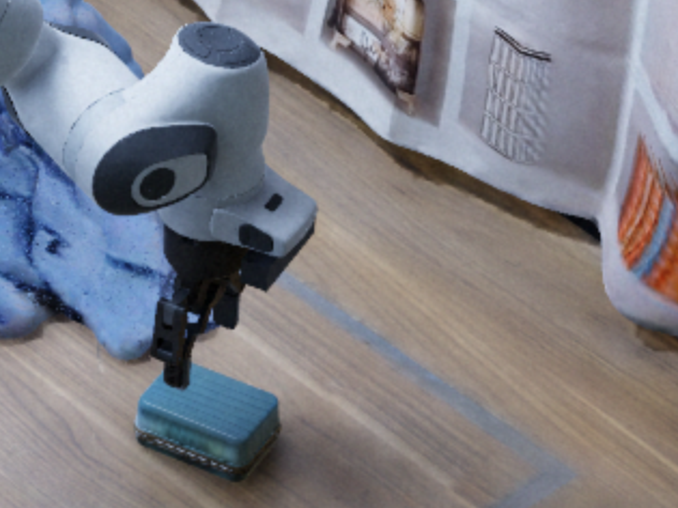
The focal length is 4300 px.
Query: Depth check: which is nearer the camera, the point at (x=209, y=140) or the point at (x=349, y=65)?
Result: the point at (x=209, y=140)
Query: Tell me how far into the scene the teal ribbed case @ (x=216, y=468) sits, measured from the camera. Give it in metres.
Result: 3.71 metres
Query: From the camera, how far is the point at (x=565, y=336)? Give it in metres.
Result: 3.89 metres
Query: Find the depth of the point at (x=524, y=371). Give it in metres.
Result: 3.85 metres
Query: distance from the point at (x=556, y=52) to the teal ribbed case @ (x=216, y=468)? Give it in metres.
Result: 0.49 metres
